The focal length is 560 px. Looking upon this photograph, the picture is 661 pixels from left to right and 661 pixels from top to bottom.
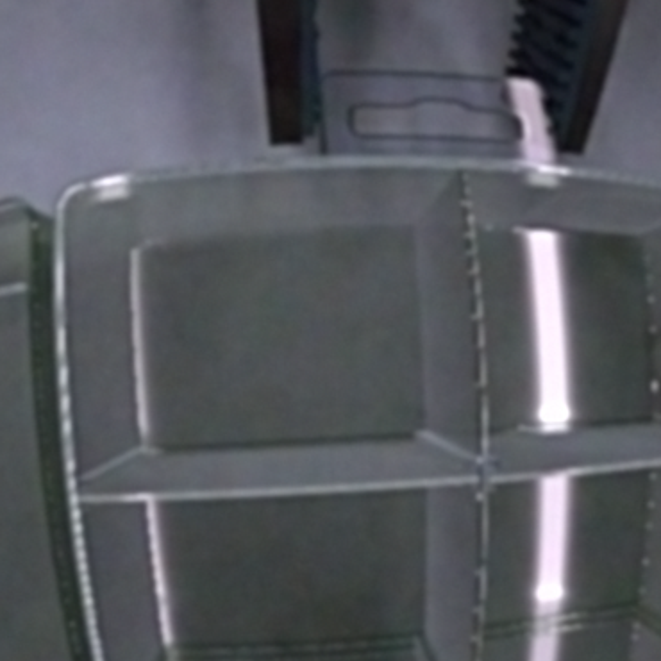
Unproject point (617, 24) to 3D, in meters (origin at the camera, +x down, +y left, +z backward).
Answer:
(-0.054, -0.049, -0.079)

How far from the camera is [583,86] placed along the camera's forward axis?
0.288 ft

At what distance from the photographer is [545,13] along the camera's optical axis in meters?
0.087

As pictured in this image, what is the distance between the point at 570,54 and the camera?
0.083 meters

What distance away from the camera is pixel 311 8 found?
0.254 ft

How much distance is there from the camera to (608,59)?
0.084 m

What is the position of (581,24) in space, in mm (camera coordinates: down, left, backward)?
(-53, -42, -80)

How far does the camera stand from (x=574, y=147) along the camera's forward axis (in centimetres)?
9.7

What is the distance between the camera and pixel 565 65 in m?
0.088

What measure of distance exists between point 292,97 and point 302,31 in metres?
0.012

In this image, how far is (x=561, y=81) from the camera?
0.295 ft

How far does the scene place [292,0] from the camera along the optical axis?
0.076 meters

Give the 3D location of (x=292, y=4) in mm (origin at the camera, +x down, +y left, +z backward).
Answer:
(-50, 5, -76)
